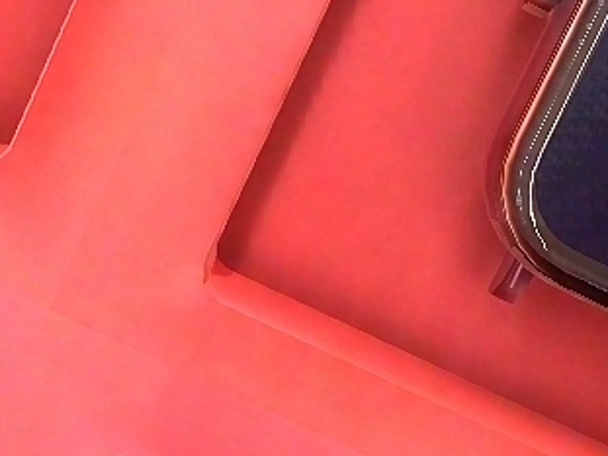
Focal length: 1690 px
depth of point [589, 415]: 14.3cm
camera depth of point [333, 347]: 12.9cm
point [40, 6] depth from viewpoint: 13.8cm
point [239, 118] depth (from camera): 12.5cm
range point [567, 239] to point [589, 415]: 2.2cm
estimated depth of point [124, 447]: 12.8cm
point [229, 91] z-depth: 12.5cm
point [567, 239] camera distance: 12.7cm
